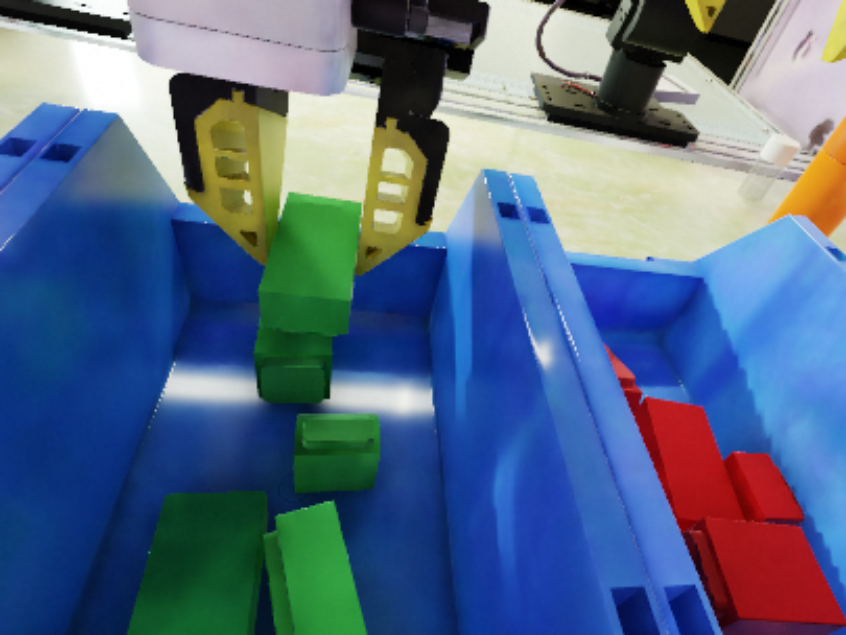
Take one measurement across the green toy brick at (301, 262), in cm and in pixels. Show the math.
True span ≈ 3.2 cm
Endpoints: (267, 259), (354, 269)
Span in pixels = √((354 - 267)² + (269 - 259)²) = 88 px
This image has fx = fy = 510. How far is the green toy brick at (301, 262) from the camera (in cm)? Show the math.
Depth = focal length · true span / span in pixels = 510 · 3.2 / 88 = 18.5 cm
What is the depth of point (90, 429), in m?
0.17
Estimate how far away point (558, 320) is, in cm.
14.9
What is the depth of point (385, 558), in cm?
19.6
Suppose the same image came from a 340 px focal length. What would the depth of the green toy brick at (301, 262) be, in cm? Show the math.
Depth = focal length · true span / span in pixels = 340 · 3.2 / 88 = 12.4 cm
